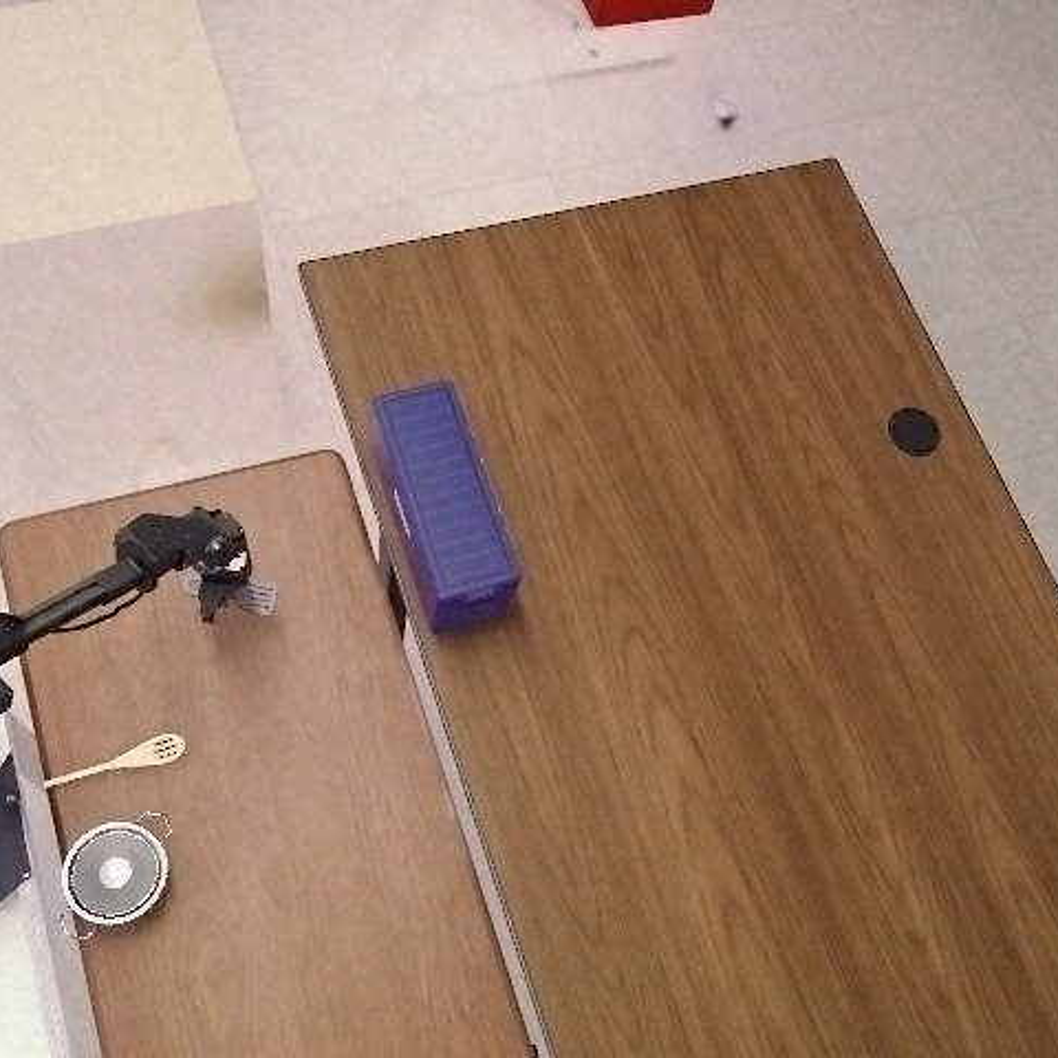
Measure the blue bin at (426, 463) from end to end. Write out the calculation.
Real span: about 25.4 cm
Endpoints: (406, 390), (482, 621)
Span in pixels = sqrt((482 - 406)^2 + (621 - 390)^2) = 243 px
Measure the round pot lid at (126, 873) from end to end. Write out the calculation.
Real span: about 9.9 cm
Endpoints: (61, 873), (166, 873)
Span in pixels = 166 - 61 = 105 px
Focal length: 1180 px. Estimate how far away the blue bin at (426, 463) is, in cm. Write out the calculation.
Depth = focal length * real span / span in pixels = 1180 * 25.4 / 243 = 123.3 cm
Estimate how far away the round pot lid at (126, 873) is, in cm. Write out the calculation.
Depth = focal length * real span / span in pixels = 1180 * 9.9 / 105 = 111.3 cm
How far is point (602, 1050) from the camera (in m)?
1.129
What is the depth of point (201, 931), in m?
1.202
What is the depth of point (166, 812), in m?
1.240
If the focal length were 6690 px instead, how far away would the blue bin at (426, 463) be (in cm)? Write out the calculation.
Depth = focal length * real span / span in pixels = 6690 * 25.4 / 243 = 699.3 cm
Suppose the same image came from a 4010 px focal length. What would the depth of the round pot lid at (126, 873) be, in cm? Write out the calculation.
Depth = focal length * real span / span in pixels = 4010 * 9.9 / 105 = 378.1 cm
